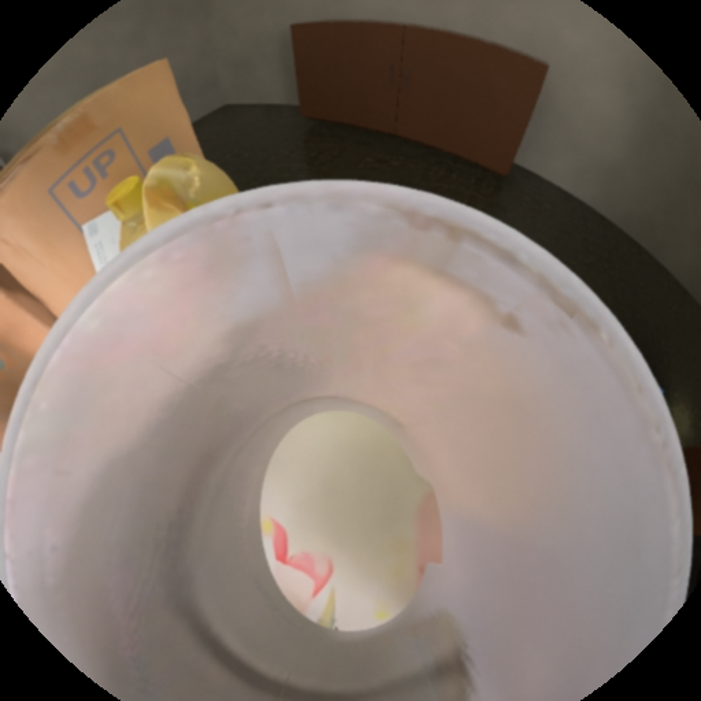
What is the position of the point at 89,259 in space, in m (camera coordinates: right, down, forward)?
(-0.242, -0.085, 0.181)

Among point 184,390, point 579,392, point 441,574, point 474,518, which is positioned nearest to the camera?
point 579,392

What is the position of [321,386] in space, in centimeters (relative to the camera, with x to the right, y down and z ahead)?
(-1.0, 1.3, 10.1)

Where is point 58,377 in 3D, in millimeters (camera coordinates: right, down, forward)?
(-34, 3, 21)

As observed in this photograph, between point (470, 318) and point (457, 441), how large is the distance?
4.5 cm

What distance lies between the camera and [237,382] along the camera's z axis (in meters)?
0.07

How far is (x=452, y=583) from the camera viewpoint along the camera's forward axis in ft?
0.26

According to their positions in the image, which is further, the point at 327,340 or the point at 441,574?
the point at 441,574

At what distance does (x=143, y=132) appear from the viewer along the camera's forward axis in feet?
0.53

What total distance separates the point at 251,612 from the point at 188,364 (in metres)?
0.10

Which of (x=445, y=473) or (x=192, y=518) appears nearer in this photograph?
(x=192, y=518)

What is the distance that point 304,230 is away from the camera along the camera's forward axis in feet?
0.10

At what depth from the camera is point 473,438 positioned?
0.201 feet

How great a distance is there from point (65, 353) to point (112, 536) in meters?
0.04

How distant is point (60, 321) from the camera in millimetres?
22

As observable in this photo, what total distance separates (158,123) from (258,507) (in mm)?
322

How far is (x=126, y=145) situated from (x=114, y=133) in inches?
0.75

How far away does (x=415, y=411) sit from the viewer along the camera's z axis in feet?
0.28

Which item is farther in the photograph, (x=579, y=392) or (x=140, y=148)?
(x=140, y=148)

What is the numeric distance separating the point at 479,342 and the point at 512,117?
6.137 ft

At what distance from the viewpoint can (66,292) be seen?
0.559ft

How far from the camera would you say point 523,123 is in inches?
41.35

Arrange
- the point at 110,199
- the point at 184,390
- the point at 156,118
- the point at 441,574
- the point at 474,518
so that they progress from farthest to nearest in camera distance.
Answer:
the point at 156,118 → the point at 110,199 → the point at 441,574 → the point at 474,518 → the point at 184,390
